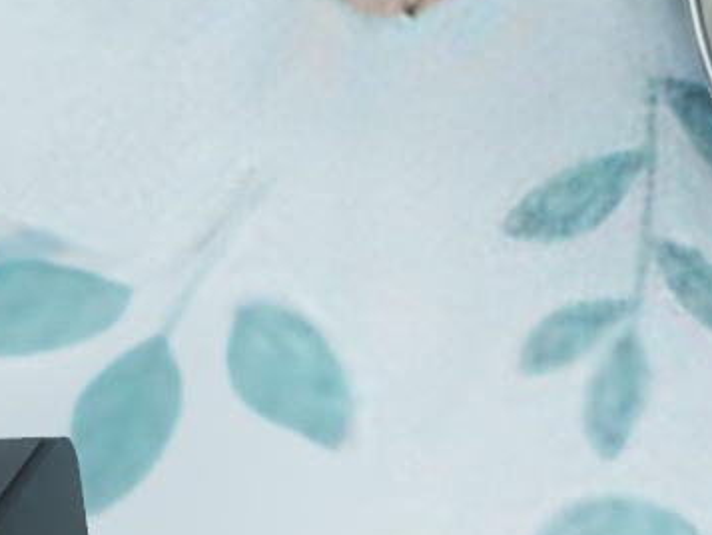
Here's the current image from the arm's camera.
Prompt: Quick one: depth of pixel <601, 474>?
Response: 29.2 centimeters

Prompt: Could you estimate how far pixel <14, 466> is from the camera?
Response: 13.9 centimeters

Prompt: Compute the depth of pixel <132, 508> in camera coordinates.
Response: 29.6 centimeters

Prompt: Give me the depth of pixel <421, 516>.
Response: 29.6 centimeters

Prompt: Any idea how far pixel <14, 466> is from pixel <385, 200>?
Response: 14.3 centimeters

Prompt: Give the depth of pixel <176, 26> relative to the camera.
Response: 26.5 centimeters

